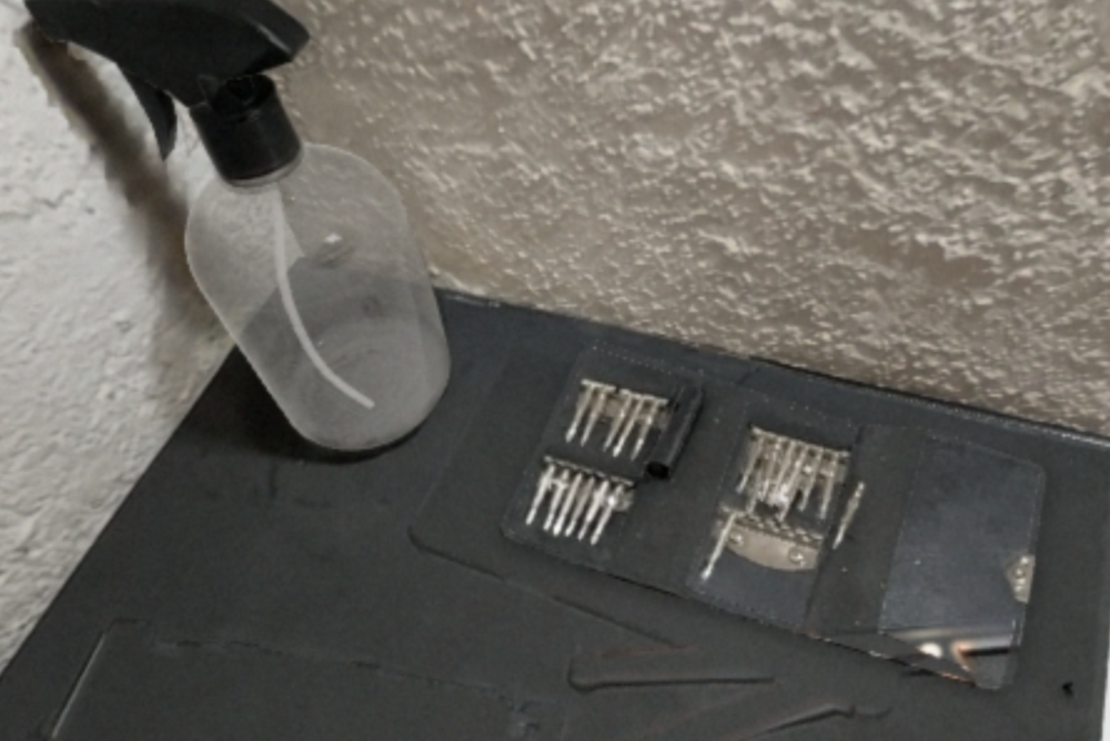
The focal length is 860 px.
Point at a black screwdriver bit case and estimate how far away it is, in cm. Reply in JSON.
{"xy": [729, 542], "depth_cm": 34.1}
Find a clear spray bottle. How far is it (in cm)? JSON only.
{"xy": [323, 260], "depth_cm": 30.5}
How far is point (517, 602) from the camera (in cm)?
34.2
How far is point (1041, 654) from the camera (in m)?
0.310
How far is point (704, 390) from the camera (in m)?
0.383
